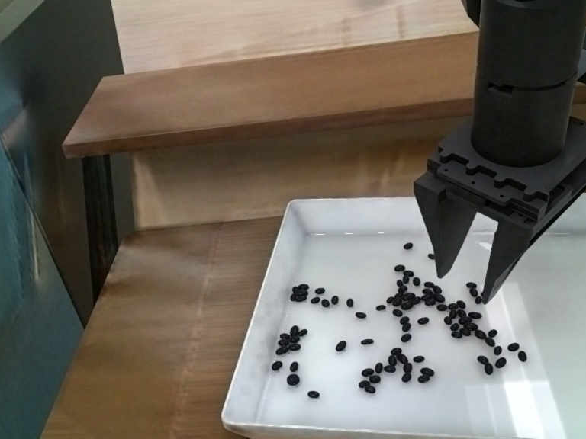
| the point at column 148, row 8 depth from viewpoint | 744 mm |
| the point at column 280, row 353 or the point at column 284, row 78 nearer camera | the point at column 280, row 353 |
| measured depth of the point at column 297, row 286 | 597 mm |
